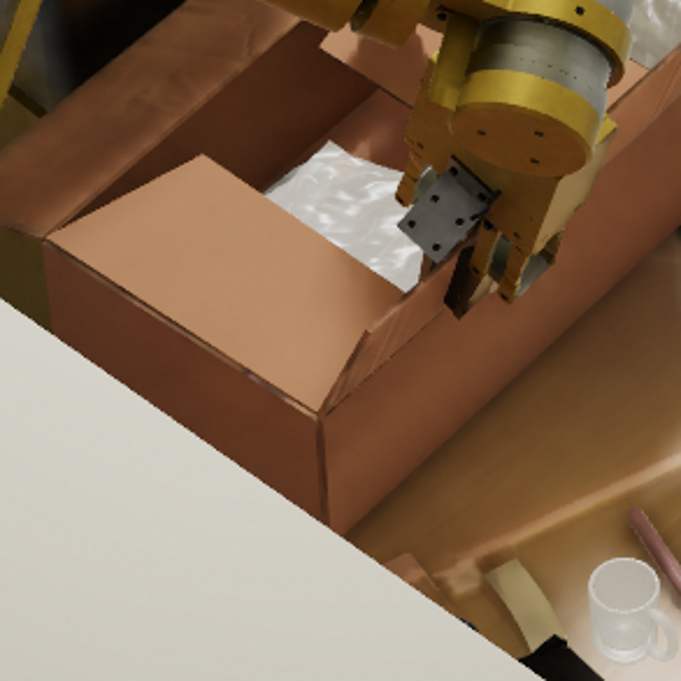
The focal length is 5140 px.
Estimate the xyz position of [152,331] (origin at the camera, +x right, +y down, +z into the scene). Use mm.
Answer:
(-94, -5, 2575)

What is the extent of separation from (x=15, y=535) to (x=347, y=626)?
4.84 inches

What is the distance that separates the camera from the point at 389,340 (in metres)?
2.500

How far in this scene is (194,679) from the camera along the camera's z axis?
1741mm

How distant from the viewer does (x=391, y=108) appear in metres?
2.777

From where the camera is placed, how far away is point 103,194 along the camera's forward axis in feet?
8.604

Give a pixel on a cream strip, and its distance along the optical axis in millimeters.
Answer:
(517, 584), 2564 millimeters

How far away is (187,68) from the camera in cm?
269.3

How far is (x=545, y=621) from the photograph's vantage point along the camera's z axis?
2.548 metres

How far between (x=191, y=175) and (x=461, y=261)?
199 mm

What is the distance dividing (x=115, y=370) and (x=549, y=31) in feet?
1.820

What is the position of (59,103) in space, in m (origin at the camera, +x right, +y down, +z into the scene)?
(-0.148, -0.125, 2.713)

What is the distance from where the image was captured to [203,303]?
100.94 inches

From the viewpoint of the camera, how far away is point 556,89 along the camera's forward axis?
2.123 m
